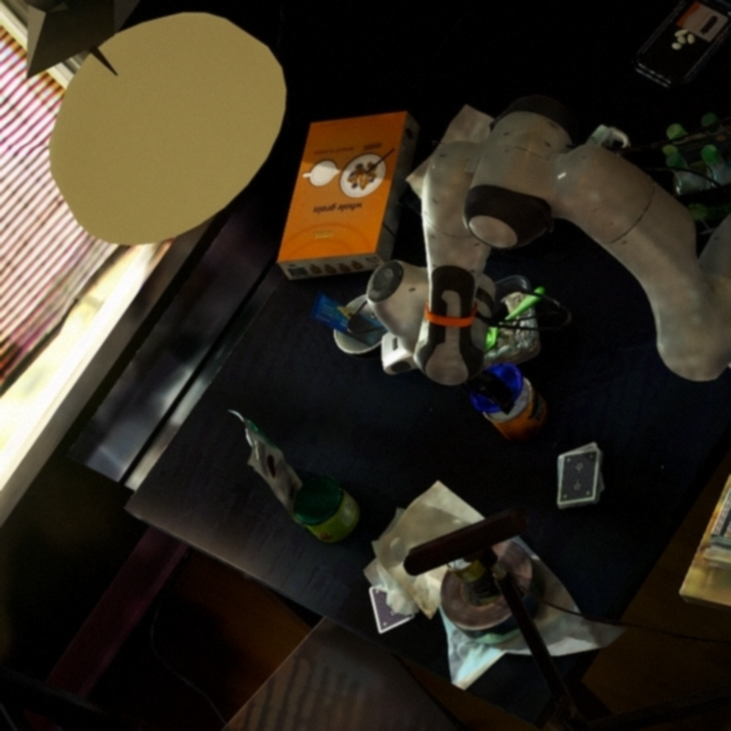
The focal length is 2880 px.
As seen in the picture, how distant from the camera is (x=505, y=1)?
500.0cm

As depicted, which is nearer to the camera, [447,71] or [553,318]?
[553,318]

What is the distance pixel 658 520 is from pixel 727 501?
0.577ft

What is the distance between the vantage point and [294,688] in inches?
189.76

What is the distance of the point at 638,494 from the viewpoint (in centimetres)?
431.8

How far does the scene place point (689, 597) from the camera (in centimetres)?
412.1

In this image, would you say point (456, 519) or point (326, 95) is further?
point (326, 95)

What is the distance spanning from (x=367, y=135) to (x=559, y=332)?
0.58m

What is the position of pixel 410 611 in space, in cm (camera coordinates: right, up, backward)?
(6.9, -37.5, -440.2)

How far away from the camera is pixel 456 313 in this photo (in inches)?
158.25

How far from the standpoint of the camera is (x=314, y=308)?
468.8 centimetres

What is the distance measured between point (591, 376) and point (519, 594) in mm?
767

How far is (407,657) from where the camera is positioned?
4370mm

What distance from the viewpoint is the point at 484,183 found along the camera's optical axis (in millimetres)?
3775

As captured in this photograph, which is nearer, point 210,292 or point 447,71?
point 447,71

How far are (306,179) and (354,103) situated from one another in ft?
1.87

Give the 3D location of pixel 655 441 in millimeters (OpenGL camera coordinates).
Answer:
(437, -114, -4354)
